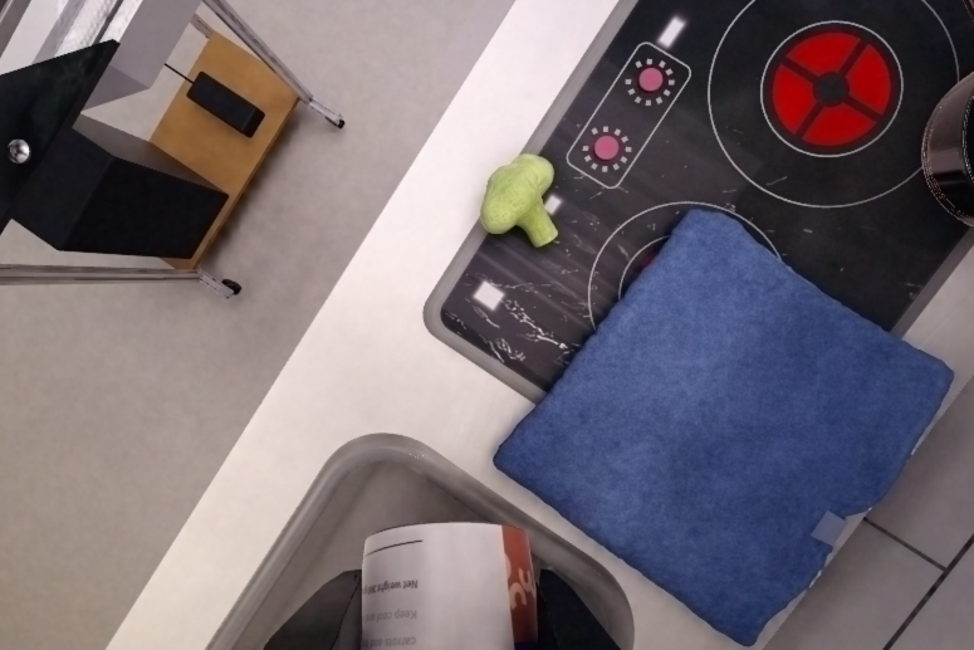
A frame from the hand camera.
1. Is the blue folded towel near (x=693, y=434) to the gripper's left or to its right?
Right.
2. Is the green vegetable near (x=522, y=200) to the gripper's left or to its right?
Right.
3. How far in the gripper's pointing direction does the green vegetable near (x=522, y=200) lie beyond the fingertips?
0.025 m.
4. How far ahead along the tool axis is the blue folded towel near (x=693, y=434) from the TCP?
0.047 m.
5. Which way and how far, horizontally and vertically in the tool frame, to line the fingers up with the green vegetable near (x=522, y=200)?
Right by 0.030 m / up by 0.140 m.
